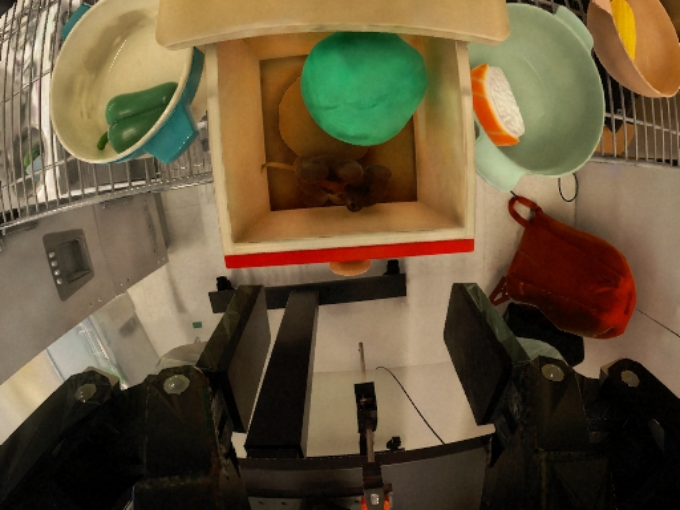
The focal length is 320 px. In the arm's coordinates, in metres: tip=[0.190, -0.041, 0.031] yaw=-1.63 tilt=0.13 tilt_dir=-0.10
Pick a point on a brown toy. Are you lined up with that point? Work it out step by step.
Brown toy: at (345, 189)
Going straight down, the gripper lands at: (350, 246)
Gap right in the picture ≈ -0.002 m
Gap up in the picture ≈ 0.030 m
Picture right, in the arm's axes = (cos(yaw), sin(yaw)) = (cos(-1.63), sin(-1.63)) = (-0.059, -0.998)
Picture up, in the arm's axes = (-sin(yaw), cos(yaw)) = (0.998, -0.059)
Move = gap right × picture right + gap up × picture up = -0.002 × (-0.059, -0.998) + 0.030 × (0.998, -0.059) = (0.030, 0.000) m
Goal = tip + move = (0.190, -0.041) + (0.030, 0.000) = (0.220, -0.041) m
Length of the move = √(0.030² + 0.000²) = 0.030 m
Lined up (within 0.02 m)? 0.030 ≥ 0.02, so no
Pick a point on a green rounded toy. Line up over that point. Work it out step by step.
Green rounded toy: at (345, 101)
Going straight down, the gripper lands at: (350, 246)
Gap right in the picture ≈ -0.003 m
Gap up in the picture ≈ 0.072 m
Picture right, in the arm's axes = (cos(yaw), sin(yaw)) = (cos(-1.63), sin(-1.63)) = (-0.059, -0.998)
Picture up, in the arm's axes = (-sin(yaw), cos(yaw)) = (0.998, -0.059)
Move = gap right × picture right + gap up × picture up = -0.003 × (-0.059, -0.998) + 0.072 × (0.998, -0.059) = (0.072, -0.001) m
Goal = tip + move = (0.190, -0.041) + (0.072, -0.001) = (0.262, -0.042) m
Length of the move = √(0.072² + (-0.001)²) = 0.072 m
Lined up before the move (within 0.02 m)? 0.072 ≥ 0.02, so no
